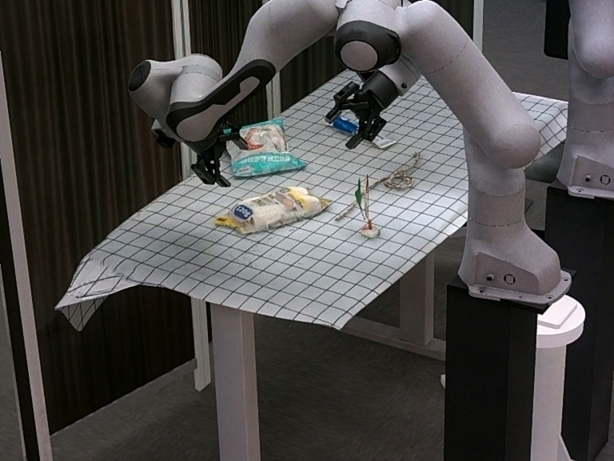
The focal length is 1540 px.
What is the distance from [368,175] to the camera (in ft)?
11.584

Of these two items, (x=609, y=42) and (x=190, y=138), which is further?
(x=609, y=42)

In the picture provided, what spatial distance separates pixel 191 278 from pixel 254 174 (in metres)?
0.474

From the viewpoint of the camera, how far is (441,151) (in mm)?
3635

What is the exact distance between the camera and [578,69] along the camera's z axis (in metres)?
3.362

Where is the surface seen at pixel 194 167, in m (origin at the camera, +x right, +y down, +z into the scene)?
(-0.230, -0.128, 3.154)

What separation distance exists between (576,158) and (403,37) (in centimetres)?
75.4

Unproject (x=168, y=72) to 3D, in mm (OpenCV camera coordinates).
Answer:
(-269, -307, 2997)

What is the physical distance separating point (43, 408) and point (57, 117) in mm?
750

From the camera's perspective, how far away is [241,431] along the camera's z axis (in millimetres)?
3419

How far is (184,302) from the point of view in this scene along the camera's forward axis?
3.944 meters

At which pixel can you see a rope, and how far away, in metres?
(416, 155), 3.601 metres

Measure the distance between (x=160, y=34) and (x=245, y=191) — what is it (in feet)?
1.444

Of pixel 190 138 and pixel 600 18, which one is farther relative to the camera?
pixel 600 18

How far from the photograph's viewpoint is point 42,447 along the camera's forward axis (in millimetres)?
3048

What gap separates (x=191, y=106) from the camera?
292.6 centimetres

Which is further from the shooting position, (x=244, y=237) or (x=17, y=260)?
(x=244, y=237)

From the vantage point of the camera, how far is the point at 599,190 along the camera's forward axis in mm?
3399
